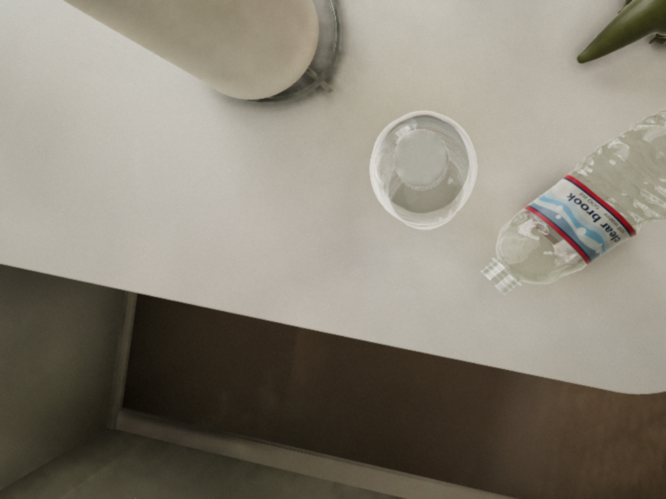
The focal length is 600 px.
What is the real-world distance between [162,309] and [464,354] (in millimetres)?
965

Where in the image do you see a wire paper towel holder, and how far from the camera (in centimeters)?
(320,79), 48.8 centimeters

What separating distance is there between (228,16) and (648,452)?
1.195 m

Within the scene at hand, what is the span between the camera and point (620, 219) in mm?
415

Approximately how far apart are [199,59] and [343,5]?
0.176 metres

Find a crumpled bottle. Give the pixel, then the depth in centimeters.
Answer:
[605,180], 42.8 centimeters

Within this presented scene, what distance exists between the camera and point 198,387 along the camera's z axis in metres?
1.312

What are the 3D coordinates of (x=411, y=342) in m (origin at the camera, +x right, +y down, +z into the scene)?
(0.065, 0.077, 0.495)

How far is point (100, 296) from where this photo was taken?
1217mm

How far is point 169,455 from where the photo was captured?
1248mm

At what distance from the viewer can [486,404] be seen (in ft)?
3.984

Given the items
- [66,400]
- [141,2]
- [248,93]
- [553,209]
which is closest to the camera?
[141,2]

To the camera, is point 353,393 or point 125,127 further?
point 353,393

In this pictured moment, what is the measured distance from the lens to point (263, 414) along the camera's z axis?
1290 millimetres

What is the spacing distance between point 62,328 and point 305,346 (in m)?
0.477

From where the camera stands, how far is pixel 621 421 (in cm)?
117.4

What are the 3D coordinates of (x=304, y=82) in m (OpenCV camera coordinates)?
(-0.024, -0.141, 0.505)

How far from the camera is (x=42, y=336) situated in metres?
1.047
